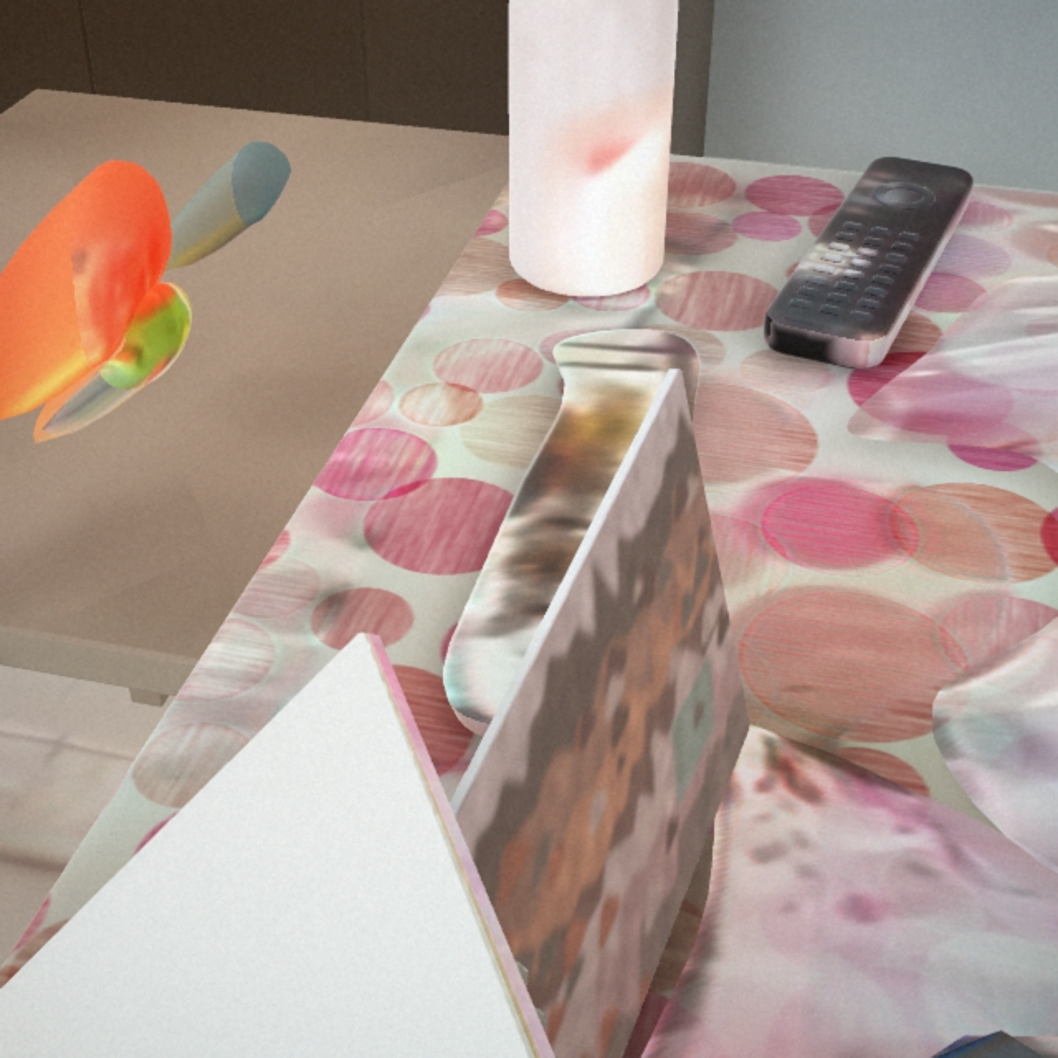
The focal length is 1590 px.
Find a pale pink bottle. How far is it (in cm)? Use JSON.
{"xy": [594, 204], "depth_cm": 68.1}
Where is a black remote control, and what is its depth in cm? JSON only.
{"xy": [858, 252], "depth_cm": 70.9}
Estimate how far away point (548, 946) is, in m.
0.325
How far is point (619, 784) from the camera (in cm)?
36.1
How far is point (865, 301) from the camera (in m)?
0.670
